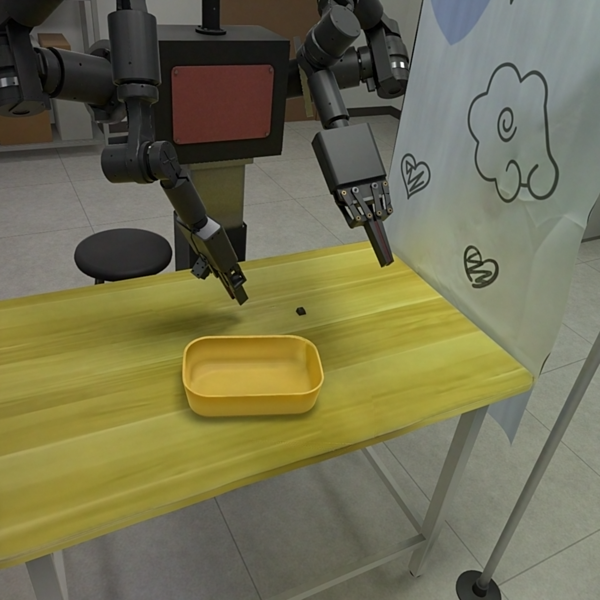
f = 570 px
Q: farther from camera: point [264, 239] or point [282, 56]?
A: Point [264, 239] is further away.
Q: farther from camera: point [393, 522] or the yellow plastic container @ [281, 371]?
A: Point [393, 522] is further away.
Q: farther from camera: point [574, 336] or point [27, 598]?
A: Point [574, 336] is further away.
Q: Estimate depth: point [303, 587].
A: It's roughly 4.4 feet from the lens.
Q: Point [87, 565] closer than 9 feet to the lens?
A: Yes
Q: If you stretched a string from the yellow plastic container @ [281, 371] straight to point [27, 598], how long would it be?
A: roughly 3.1 feet
